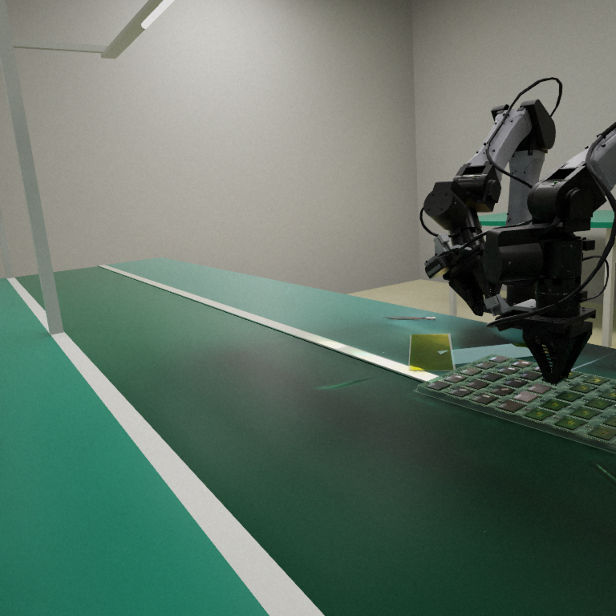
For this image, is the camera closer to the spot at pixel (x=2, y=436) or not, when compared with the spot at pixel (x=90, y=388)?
yes
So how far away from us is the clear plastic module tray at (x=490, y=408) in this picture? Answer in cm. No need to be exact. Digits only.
72
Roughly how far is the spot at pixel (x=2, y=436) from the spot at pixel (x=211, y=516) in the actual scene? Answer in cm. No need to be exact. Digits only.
41
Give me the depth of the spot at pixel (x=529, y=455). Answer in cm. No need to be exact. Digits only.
61
